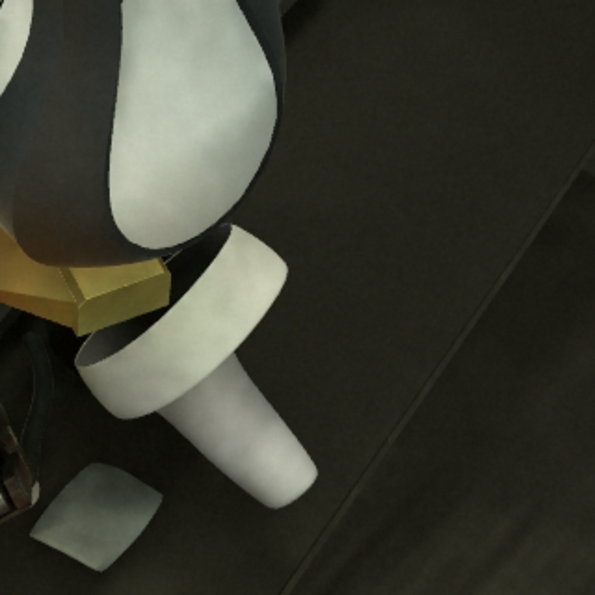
- Seen from the camera, which is farther off, the controller at (242,276) or the small grey slab at (97,514)? Format: JSON
- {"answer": "small grey slab"}
- how wide the small grey slab at (97,514) is (centimeters)? Format: JSON
- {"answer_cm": 4.0}
